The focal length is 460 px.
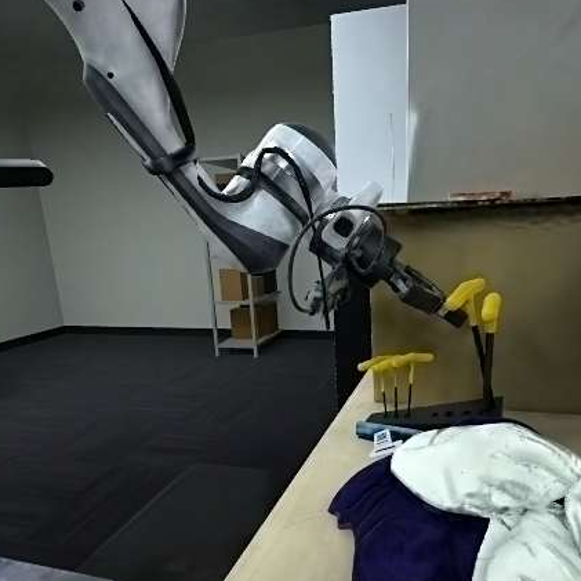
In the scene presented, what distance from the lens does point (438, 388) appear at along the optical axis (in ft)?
2.410

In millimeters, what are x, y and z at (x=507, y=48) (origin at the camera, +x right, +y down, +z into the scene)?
(561, -611, 1208)

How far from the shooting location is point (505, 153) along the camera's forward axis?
1235 millimetres

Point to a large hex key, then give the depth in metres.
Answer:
(453, 301), 0.544 metres

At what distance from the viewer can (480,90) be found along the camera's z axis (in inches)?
48.81

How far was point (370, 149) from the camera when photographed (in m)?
2.283

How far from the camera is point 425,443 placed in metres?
0.430

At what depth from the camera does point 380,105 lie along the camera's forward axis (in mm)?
2242

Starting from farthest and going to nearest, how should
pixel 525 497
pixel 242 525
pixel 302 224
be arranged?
pixel 242 525 → pixel 302 224 → pixel 525 497

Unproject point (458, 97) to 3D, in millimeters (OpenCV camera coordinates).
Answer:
(457, -509, 1261)

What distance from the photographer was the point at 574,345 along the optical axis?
650 mm

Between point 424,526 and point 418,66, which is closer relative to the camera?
point 424,526

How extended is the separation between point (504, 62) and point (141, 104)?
1.114 meters

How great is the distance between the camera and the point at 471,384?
71.4 centimetres

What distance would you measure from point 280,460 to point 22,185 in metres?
1.920

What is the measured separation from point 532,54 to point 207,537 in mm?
1917

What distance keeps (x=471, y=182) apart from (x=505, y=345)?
0.720 meters

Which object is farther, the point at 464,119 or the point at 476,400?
the point at 464,119
